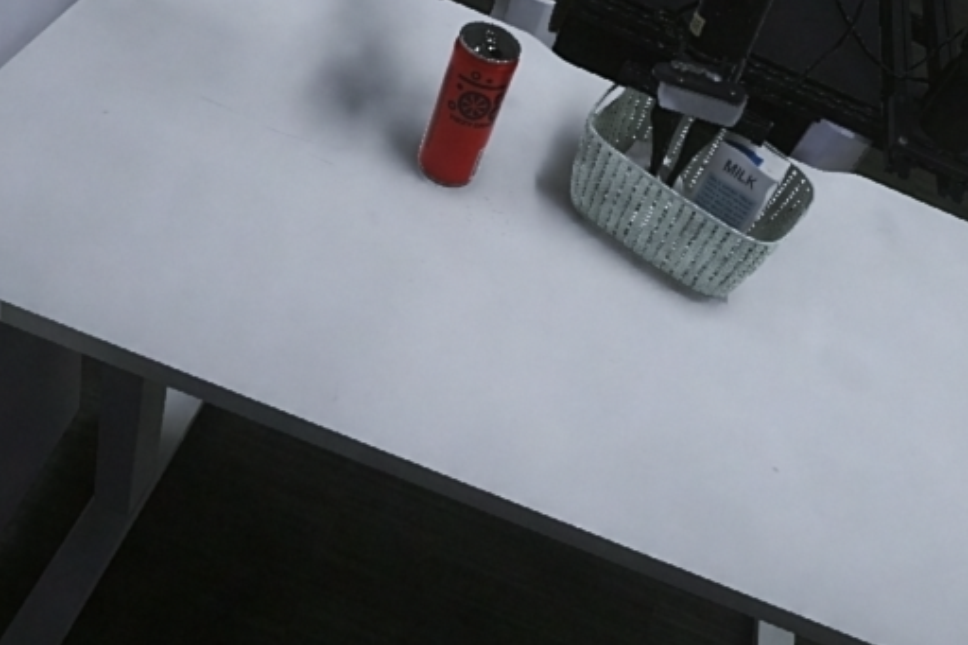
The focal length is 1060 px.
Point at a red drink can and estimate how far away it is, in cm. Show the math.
Location: (484, 72)
Edge pixels: (442, 185), (495, 24)
Size in pixels = sqrt((495 - 442)**2 + (185 - 24)**2) = 169 px
Physical size ~ 15.1 cm
Depth = focal length * physical size / size in pixels = 1060 * 15.1 / 169 = 94.7 cm
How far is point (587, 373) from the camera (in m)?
0.875
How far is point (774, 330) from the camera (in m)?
0.988
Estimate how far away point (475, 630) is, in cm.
150.8
